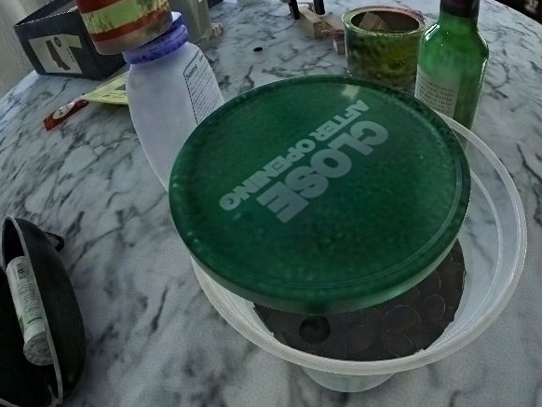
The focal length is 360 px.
Find the distance between the green hot sauce bottle @ column 467, row 54 and the camera. [millimeters]
180 mm
between the red capped jar @ column 128, row 11 and the wooden block @ column 312, row 24 which is further from camera
The wooden block
How far does the red packet @ column 52, row 121 lie from the point of view of this shot? [millimeters]
409 mm
